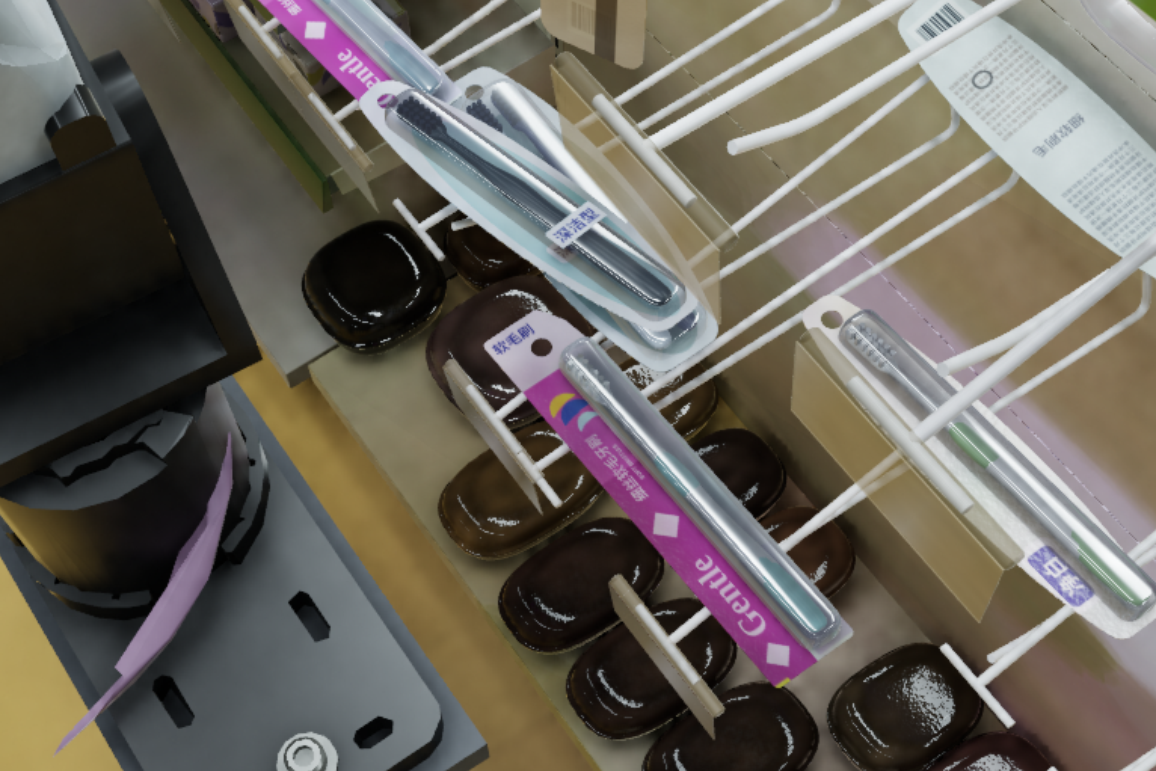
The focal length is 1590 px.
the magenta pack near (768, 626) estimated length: 22.8 centimetres
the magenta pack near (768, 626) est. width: 4.4 centimetres
